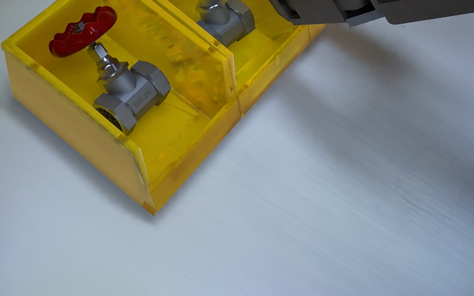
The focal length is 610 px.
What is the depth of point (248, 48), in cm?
62.3
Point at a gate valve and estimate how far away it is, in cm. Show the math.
Position in the image: (120, 104)
Edges: (75, 22), (146, 113)
Size in the image = √((146 − 75)² + (113 − 22)²) = 115 px
Actual size ≈ 9.5 cm
Distance = focal length × actual size / size in the image = 610 × 9.5 / 115 = 50.4 cm
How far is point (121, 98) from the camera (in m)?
0.516
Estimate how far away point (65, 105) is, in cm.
47.9
